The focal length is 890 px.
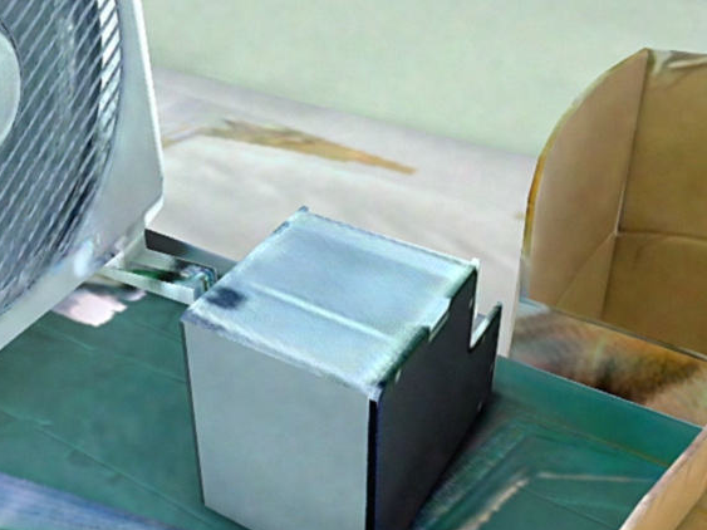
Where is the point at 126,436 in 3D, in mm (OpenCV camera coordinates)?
(-152, 113, 583)

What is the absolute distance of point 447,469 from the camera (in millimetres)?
569

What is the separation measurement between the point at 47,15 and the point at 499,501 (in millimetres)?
426

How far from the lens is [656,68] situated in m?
1.026

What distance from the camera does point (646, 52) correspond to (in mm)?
1010

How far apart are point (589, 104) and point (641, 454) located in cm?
43.2

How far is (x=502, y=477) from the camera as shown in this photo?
56.5cm

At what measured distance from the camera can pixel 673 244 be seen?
116.8 cm

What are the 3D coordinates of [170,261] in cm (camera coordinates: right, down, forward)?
(-15.0, -0.3, 70.8)

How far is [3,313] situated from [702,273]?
0.911m

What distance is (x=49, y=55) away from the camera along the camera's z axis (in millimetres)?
586

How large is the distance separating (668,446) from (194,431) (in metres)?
0.299

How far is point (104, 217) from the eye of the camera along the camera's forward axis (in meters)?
0.637

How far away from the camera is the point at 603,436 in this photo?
1.951 ft
